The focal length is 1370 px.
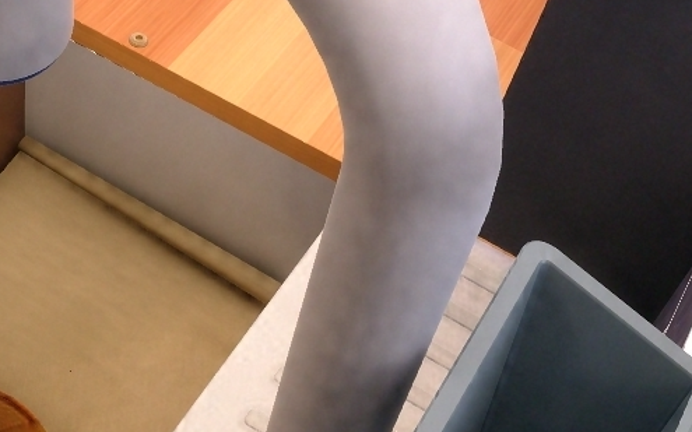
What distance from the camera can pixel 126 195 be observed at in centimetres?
56.6

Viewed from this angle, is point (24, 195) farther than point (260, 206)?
Yes

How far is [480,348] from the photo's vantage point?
252mm

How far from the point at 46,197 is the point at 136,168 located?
0.043 meters

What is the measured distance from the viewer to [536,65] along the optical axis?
416mm

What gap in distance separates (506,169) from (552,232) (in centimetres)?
2.8

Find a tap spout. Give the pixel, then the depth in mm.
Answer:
[368,23], 198 mm

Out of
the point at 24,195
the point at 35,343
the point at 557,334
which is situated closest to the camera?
the point at 557,334

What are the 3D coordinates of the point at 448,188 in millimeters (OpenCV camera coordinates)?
(16, -4, 211)

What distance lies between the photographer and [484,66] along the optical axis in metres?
0.205

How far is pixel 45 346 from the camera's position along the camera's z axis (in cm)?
53.1

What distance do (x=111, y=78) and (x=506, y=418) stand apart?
0.277 metres

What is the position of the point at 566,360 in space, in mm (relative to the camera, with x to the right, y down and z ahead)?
(44, 29, 273)

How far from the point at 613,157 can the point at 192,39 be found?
0.173m

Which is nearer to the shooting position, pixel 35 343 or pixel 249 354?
pixel 249 354

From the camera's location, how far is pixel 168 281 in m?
0.561

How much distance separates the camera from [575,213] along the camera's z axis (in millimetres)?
449

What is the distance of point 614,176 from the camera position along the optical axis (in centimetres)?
43.0
